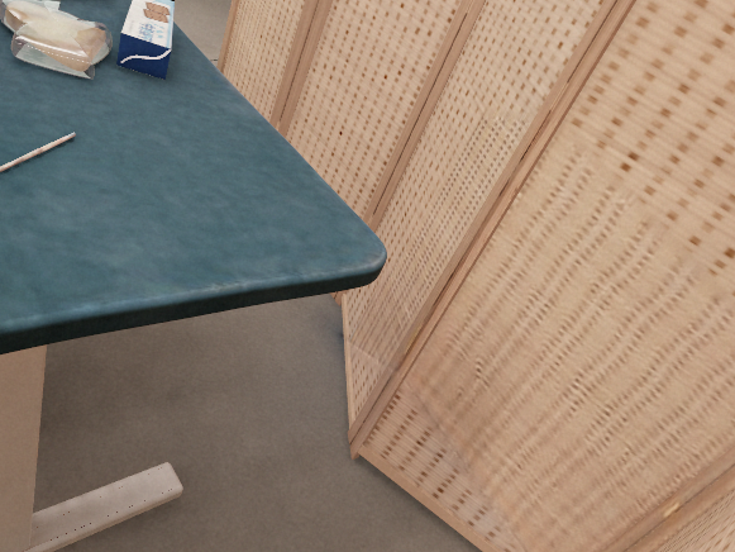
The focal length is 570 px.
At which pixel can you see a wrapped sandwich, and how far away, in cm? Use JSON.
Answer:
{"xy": [58, 47], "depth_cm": 69.0}

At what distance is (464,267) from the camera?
1027 millimetres

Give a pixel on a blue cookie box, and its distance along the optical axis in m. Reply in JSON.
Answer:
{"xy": [143, 15], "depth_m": 0.817}

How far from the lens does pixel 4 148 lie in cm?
54.9

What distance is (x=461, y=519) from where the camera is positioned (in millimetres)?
1250

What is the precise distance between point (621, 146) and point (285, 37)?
49.05 inches

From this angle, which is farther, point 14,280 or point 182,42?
point 182,42

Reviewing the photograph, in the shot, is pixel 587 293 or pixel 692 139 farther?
pixel 587 293

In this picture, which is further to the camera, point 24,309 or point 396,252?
point 396,252

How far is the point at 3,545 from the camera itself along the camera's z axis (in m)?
0.88

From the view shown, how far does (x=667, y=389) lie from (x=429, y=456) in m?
0.51

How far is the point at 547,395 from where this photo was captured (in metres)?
1.04

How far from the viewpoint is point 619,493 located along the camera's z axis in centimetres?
103.9

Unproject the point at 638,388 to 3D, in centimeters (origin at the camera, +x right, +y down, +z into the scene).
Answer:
(45.9, 19.0, 95.1)

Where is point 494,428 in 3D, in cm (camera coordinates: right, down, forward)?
(25.2, 30.3, 112.3)

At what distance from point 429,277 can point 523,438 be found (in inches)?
14.42

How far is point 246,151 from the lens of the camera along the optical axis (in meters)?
0.72

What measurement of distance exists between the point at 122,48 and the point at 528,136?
1.970 ft

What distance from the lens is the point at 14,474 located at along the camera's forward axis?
30.80 inches
